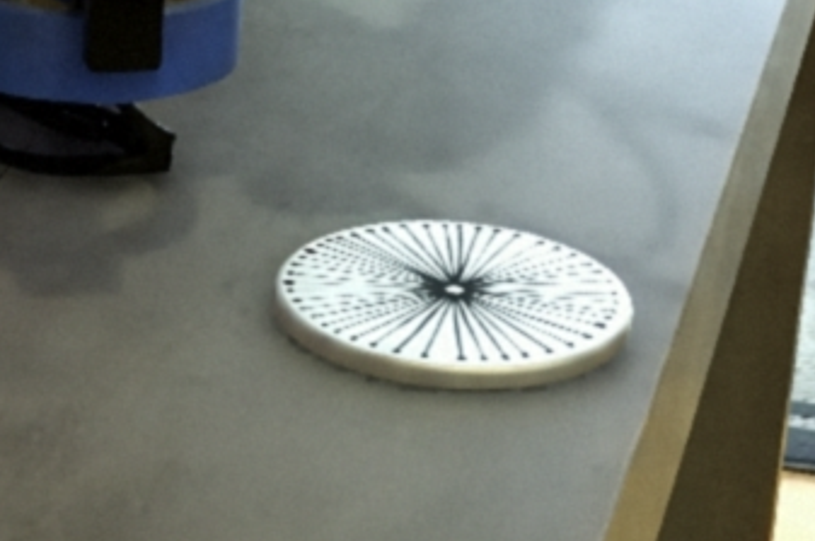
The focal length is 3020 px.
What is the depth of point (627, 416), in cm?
82.8
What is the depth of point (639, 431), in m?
0.820
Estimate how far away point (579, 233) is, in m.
0.946
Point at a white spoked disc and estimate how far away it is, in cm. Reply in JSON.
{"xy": [434, 312], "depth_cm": 86.4}
